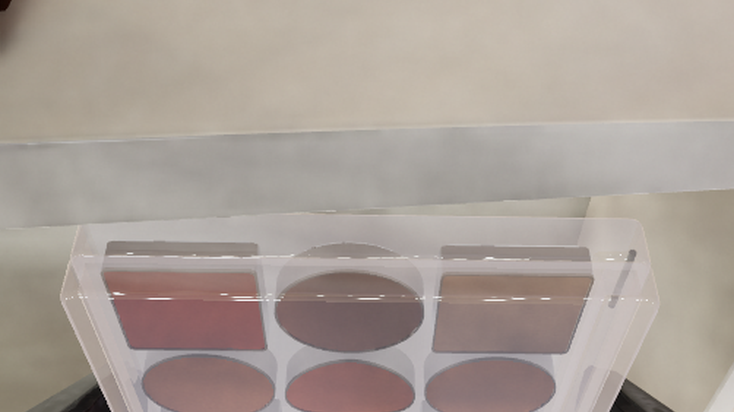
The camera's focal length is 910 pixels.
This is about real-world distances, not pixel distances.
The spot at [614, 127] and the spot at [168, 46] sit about 0.054 metres from each other.
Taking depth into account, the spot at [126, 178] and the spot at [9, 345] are 0.161 metres apart.
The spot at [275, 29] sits 0.114 metres from the camera.
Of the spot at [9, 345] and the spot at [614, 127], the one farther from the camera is the spot at [9, 345].
